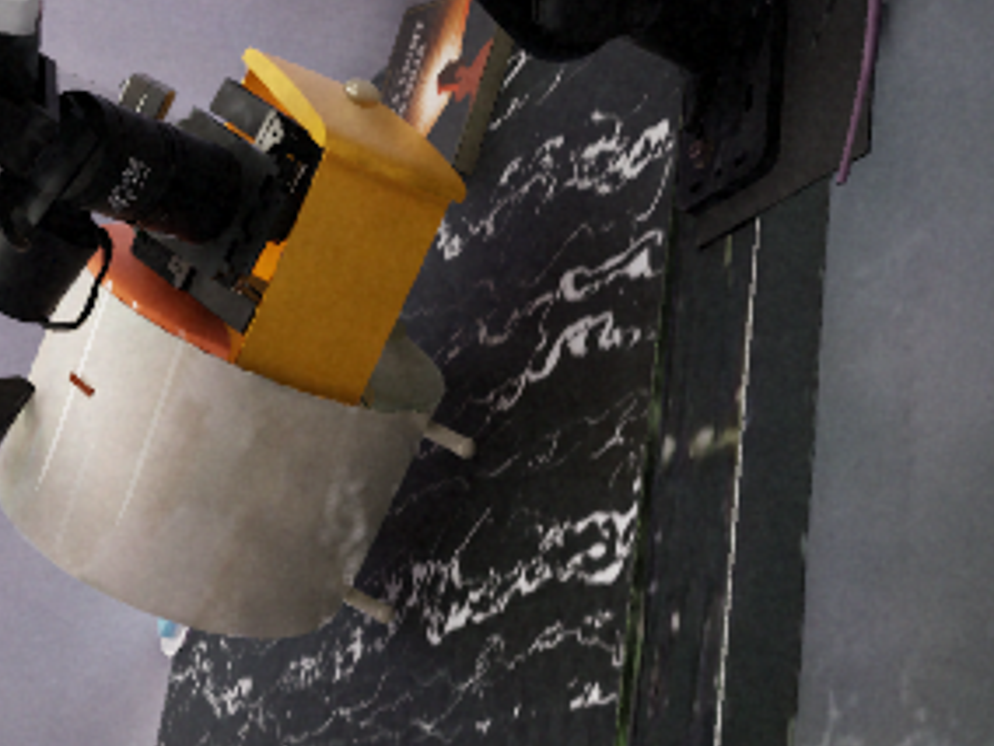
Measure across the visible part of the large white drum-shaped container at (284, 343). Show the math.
Physical size: about 32.2 cm
Endpoints: (151, 616), (395, 116)
Size in the image = sqrt((395 - 151)^2 + (616 - 116)^2) = 556 px
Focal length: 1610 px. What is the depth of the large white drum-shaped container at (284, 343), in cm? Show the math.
Depth = focal length * physical size / size in the image = 1610 * 32.2 / 556 = 93.2 cm
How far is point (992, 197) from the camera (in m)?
0.653
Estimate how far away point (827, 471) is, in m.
0.696
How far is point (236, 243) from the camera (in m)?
0.881
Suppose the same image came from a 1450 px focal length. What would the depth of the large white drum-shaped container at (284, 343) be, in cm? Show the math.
Depth = focal length * physical size / size in the image = 1450 * 32.2 / 556 = 84.0 cm
